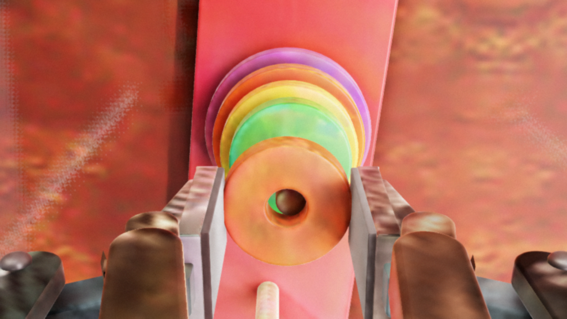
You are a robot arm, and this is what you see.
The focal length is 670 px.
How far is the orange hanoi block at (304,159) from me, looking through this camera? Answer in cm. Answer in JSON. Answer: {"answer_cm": 15.1}
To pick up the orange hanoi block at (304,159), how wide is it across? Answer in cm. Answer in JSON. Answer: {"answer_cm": 2.9}
